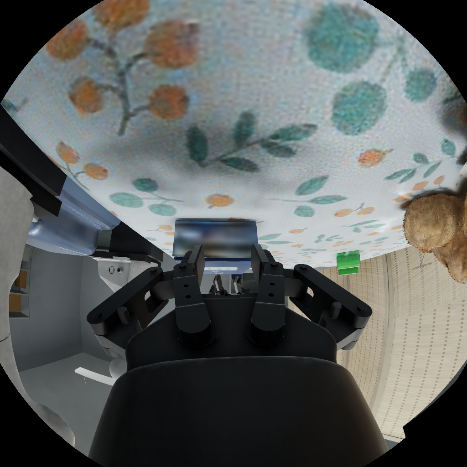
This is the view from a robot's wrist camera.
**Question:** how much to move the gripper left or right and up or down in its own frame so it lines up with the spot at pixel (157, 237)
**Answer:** 11.3 cm to the left, then 2.6 cm down.

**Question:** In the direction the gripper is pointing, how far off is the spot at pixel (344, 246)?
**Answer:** Roughly 17.2 cm.

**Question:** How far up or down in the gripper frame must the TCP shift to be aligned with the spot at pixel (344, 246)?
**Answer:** 6.5 cm down.

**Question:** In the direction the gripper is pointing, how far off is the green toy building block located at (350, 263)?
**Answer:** Roughly 21.0 cm.

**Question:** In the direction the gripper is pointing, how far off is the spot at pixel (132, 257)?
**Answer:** Roughly 28.0 cm.

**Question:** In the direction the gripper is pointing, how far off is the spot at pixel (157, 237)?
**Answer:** Roughly 13.0 cm.

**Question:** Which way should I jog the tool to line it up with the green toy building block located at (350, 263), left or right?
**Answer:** Right.

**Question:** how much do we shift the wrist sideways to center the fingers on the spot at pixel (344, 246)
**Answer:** 25.1 cm to the right.

